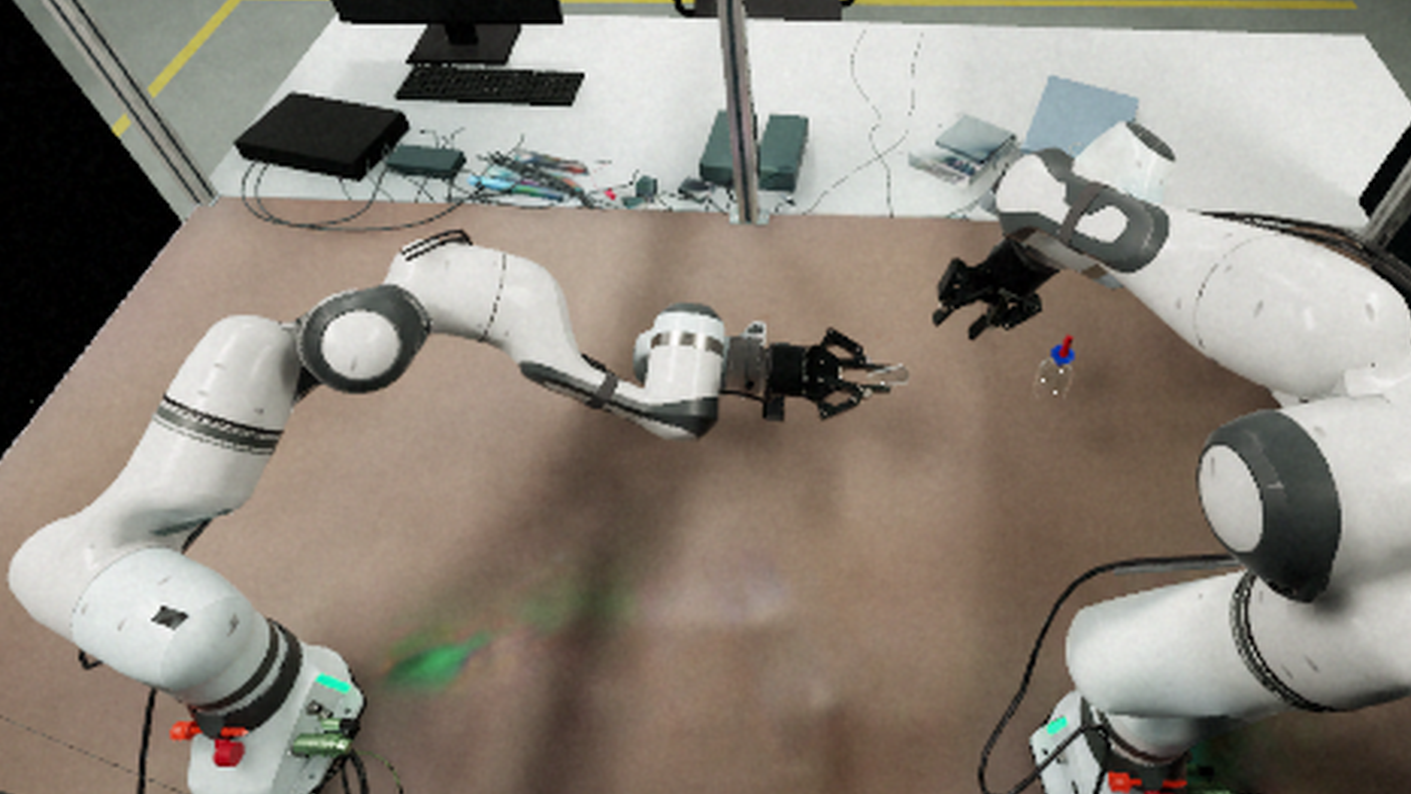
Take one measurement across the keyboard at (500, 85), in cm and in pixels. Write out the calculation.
Real size ≈ 43.1 cm
Endpoints: (403, 82), (577, 89)
Size in pixels = √((577 - 403)² + (89 - 82)²) = 174 px
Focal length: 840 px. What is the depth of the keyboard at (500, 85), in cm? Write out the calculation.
Distance = focal length × real size / size in pixels = 840 × 43.1 / 174 = 208.1 cm
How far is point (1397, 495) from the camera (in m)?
0.50
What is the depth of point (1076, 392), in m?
1.43
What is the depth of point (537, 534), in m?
1.27
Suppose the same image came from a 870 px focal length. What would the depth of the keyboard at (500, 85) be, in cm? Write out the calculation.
Distance = focal length × real size / size in pixels = 870 × 43.1 / 174 = 215.5 cm
